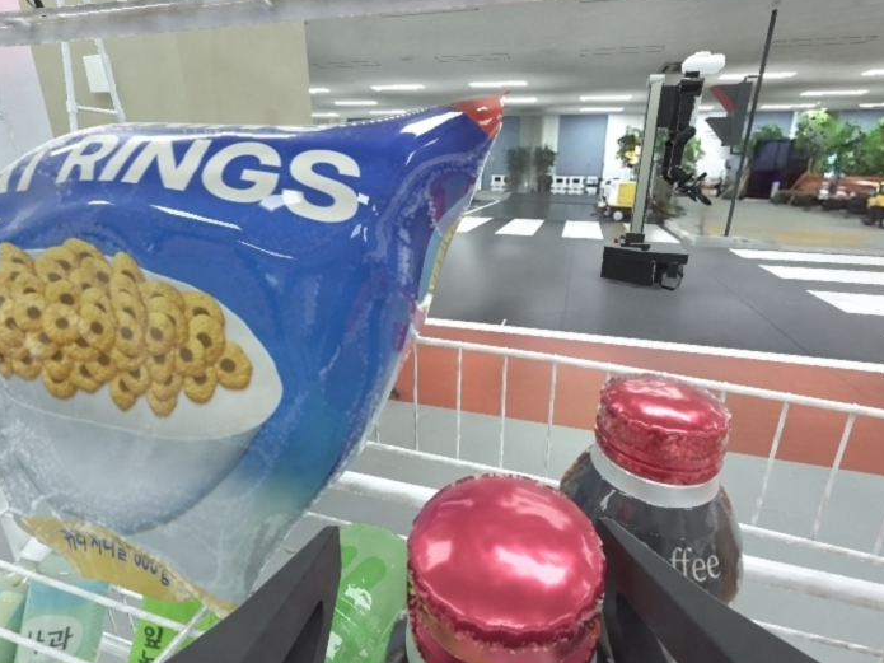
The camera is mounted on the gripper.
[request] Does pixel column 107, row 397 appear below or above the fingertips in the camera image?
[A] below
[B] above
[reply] [B]
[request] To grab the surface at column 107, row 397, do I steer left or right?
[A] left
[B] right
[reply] [A]
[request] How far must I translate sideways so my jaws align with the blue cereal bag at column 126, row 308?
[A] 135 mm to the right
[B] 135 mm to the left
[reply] [B]
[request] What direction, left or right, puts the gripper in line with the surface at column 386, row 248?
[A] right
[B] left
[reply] [B]
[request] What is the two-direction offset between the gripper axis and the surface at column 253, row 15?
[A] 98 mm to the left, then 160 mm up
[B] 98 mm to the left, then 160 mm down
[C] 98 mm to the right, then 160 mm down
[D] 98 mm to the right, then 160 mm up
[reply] [A]
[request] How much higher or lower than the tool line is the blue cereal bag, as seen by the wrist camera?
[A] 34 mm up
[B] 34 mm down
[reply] [A]
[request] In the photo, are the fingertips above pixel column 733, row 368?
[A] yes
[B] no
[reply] [B]
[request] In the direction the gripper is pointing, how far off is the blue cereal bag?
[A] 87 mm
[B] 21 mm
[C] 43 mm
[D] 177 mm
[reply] [A]
